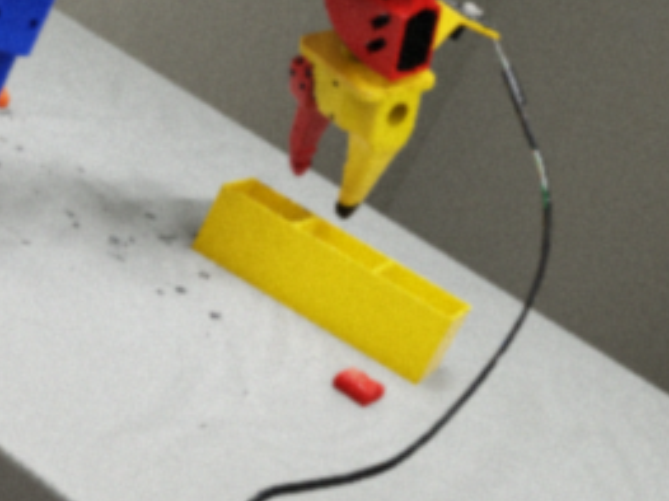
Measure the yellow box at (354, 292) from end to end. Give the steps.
Physical span ~ 14.6 cm
Edges: (211, 206), (447, 348)
Span in pixels = sqrt((447 - 211)**2 + (348 - 206)**2) = 275 px
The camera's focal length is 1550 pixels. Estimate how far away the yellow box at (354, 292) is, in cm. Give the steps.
Distance = focal length * physical span / span in pixels = 1550 * 14.6 / 275 = 82.3 cm
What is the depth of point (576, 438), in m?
0.858
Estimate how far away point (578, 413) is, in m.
0.907
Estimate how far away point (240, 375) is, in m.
0.703
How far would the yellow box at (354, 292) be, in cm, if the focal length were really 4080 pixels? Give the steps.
Distance = focal length * physical span / span in pixels = 4080 * 14.6 / 275 = 216.6 cm
